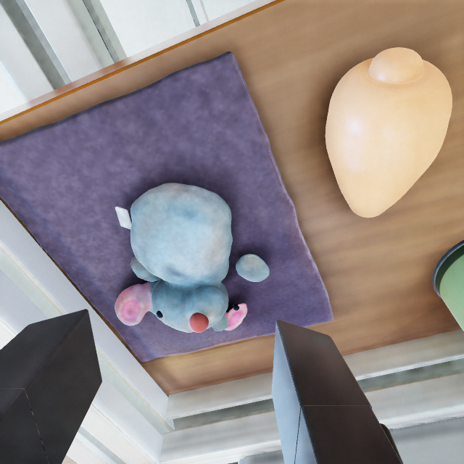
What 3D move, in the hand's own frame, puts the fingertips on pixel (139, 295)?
left by 1.0 in / down by 0.7 in / forward by 1.9 in
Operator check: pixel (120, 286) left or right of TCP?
left
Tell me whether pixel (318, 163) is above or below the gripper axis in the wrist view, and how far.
up by 1.3 in
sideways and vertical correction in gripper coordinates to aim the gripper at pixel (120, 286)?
left by 1.4 in / down by 0.8 in
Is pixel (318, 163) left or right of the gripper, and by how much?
right by 1.8 in
